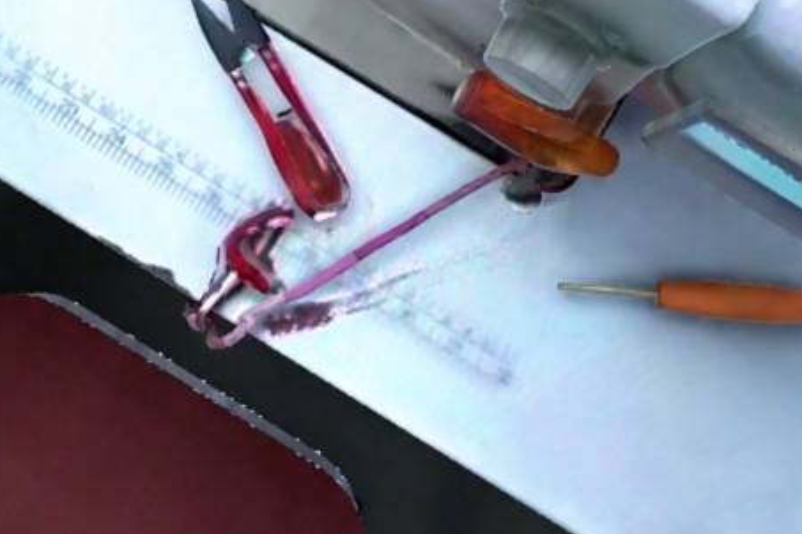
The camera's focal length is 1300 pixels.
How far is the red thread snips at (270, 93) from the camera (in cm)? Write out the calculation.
Physical span ≈ 2.3 cm
Opposite edges: (248, 106), (293, 81)
Apparent span = √((293 − 248)² + (106 − 81)²) = 51 px
Depth = focal length × physical span ÷ apparent span = 1300 × 2.3 ÷ 51 = 58.6 cm
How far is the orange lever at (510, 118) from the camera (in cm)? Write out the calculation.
Physical span ≈ 6.6 cm
Opposite edges: (451, 105), (612, 142)
Apparent span = √((612 − 451)² + (142 − 105)²) = 165 px
Depth = focal length × physical span ÷ apparent span = 1300 × 6.6 ÷ 165 = 52.0 cm
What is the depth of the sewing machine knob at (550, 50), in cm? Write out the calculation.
Physical span ≈ 3.7 cm
Opposite edges: (499, 24), (594, 72)
Apparent span = √((594 − 499)² + (72 − 24)²) = 106 px
Depth = focal length × physical span ÷ apparent span = 1300 × 3.7 ÷ 106 = 45.4 cm
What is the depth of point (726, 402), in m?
0.574
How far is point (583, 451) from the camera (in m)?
0.571
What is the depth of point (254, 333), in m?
0.576
